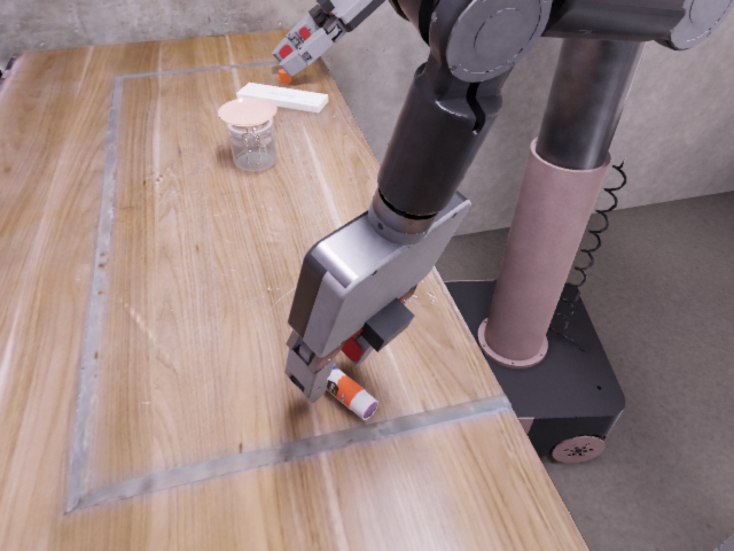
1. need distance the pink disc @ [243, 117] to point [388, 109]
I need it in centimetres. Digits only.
91.6
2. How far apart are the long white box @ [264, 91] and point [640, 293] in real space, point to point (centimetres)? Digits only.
155.5
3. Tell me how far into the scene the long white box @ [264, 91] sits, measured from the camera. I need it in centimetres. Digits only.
115.3
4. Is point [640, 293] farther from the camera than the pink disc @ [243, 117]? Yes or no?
yes
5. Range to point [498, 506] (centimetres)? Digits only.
51.7
